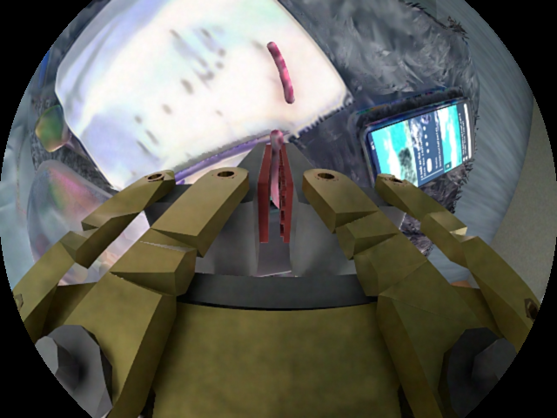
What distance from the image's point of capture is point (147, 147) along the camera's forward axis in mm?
119

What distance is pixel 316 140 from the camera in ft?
0.455

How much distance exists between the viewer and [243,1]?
0.077 m

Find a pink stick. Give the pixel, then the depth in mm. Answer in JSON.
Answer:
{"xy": [284, 75], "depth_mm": 105}

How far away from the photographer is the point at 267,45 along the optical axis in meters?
0.095

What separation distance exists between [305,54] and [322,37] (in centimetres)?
2.6

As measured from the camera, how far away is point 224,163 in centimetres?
13.4

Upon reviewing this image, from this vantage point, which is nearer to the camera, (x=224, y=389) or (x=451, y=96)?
(x=224, y=389)

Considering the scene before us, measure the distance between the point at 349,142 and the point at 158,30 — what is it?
17.7cm

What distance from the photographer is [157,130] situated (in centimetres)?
11.5

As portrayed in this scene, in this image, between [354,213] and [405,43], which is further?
[405,43]

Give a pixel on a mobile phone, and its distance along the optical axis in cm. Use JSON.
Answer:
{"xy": [432, 149], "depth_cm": 13.1}

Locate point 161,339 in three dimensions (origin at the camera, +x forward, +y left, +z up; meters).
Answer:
(0.013, 0.011, -0.013)

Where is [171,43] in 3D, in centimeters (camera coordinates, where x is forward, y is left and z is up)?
(8.6, 7.6, 11.9)

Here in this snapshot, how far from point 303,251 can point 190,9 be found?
174 mm

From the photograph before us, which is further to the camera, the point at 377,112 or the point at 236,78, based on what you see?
the point at 377,112

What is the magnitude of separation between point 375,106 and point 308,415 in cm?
17.0

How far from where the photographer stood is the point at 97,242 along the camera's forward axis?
0.86 inches

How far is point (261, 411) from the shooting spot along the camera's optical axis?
10 mm
